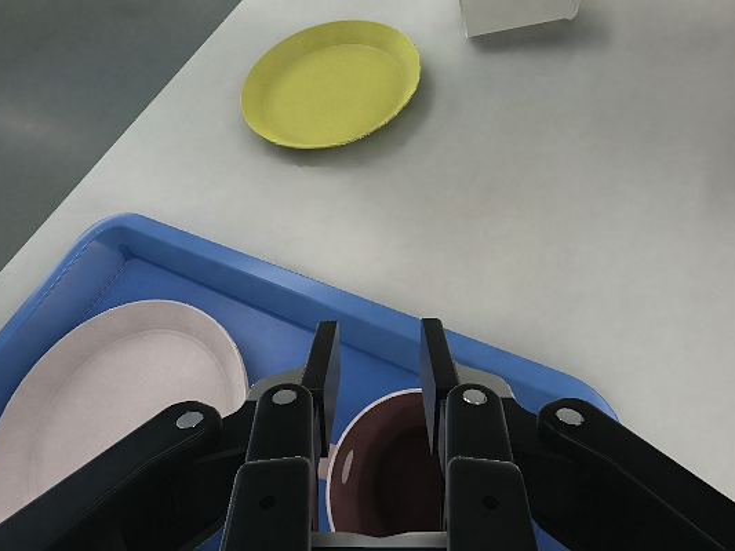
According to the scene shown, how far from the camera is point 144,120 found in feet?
1.546

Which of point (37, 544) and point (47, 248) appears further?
point (47, 248)

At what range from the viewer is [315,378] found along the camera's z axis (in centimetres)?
10.3

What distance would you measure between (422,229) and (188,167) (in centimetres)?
25.1

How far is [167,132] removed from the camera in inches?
17.86

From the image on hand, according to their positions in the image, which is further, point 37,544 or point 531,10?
point 531,10

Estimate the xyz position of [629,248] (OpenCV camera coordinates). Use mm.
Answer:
(191, -19, 296)

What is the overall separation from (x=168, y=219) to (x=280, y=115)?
15.1 centimetres

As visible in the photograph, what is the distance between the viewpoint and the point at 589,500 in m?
0.090

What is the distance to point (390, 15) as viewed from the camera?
47.6 centimetres

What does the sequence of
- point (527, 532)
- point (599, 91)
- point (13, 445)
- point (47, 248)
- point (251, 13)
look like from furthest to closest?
point (251, 13) > point (47, 248) > point (599, 91) > point (13, 445) > point (527, 532)

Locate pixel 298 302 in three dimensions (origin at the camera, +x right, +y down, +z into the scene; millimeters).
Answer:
(-49, 19, 301)

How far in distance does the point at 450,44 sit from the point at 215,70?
26.9cm

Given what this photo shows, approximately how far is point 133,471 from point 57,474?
295mm

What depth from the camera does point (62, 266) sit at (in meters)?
0.351

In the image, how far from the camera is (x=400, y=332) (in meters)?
0.269

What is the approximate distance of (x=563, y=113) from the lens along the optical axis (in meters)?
0.364
